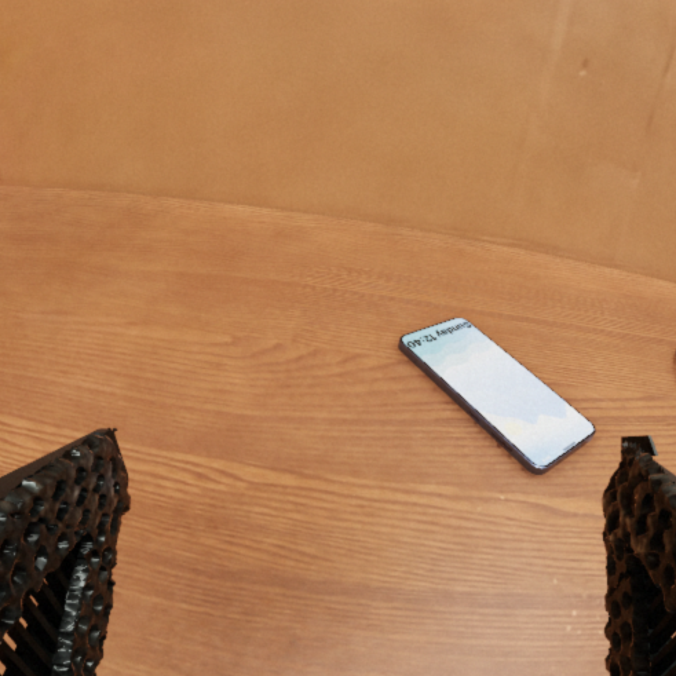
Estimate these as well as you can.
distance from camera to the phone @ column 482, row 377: 0.396 m.
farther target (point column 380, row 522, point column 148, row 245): Point column 148, row 245.
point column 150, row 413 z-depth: 0.342 m.
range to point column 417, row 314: 0.468 m.
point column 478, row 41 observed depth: 0.491 m.
